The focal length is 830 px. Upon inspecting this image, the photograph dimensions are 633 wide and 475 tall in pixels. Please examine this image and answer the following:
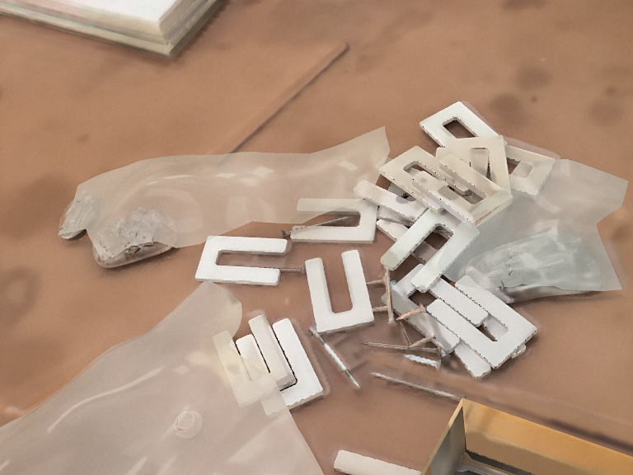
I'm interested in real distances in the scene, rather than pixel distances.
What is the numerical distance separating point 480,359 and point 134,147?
0.284m

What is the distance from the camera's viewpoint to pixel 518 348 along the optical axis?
42.6 cm

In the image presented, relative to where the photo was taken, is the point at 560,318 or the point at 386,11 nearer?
the point at 560,318

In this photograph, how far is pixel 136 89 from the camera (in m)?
0.612

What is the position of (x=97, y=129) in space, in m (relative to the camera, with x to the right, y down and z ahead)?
(-0.156, -0.077, 0.591)

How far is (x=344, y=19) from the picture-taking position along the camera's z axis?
625 mm

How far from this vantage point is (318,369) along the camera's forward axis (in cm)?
44.3

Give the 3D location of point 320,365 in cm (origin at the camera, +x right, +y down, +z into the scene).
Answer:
(0.2, 6.9, 44.4)

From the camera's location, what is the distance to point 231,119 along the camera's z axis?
0.575 meters

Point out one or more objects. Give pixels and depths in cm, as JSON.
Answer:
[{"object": "white packer", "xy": [460, 303], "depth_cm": 44.7}]

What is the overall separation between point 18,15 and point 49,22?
3.7 cm

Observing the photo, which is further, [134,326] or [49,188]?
[49,188]

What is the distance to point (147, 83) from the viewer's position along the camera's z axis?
0.614 meters

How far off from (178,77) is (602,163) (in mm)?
306

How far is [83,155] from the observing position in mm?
576

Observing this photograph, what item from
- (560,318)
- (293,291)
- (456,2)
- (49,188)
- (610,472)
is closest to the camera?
(610,472)

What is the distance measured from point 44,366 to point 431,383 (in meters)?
0.218

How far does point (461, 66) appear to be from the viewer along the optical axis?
1.879 feet
